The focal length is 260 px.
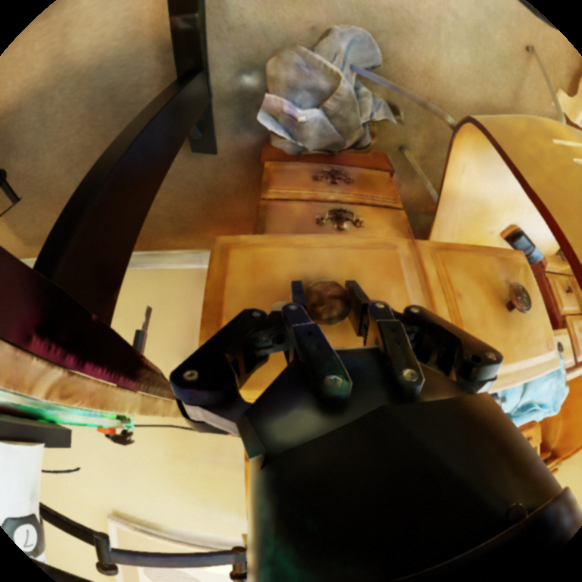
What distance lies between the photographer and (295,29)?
0.396m

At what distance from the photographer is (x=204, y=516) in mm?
671

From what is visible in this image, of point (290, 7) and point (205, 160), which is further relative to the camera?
point (205, 160)

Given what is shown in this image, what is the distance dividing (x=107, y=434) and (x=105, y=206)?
37.0 centimetres

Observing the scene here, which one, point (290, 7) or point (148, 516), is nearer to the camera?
point (290, 7)

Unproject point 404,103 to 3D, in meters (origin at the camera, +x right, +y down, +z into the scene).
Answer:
(0.331, -0.547, 0.562)

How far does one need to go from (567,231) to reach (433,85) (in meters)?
0.703

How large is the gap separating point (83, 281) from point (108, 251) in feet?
0.170

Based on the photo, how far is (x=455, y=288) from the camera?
0.188 metres

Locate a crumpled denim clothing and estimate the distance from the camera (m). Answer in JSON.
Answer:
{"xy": [308, 109], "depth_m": 0.441}

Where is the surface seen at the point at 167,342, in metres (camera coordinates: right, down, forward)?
(-0.526, 0.218, 1.001)

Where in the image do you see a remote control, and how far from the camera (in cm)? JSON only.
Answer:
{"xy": [521, 242], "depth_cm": 40.9}

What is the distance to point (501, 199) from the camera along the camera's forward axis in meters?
0.358

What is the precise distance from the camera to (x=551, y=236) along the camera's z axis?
0.390 m

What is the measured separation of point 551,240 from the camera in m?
0.399

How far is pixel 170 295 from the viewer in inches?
43.45

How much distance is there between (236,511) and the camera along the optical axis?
27.38 inches

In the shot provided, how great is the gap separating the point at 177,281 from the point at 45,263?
1.039 meters

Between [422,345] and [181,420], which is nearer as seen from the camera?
[422,345]
